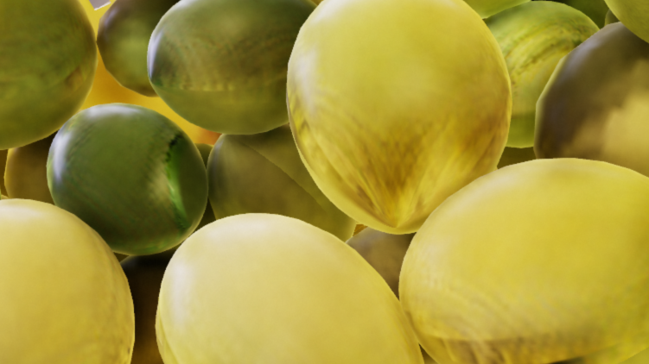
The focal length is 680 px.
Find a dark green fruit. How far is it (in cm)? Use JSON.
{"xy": [117, 148], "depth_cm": 17.0}
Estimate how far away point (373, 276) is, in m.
0.128
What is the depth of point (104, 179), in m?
0.167
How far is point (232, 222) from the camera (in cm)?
13.2
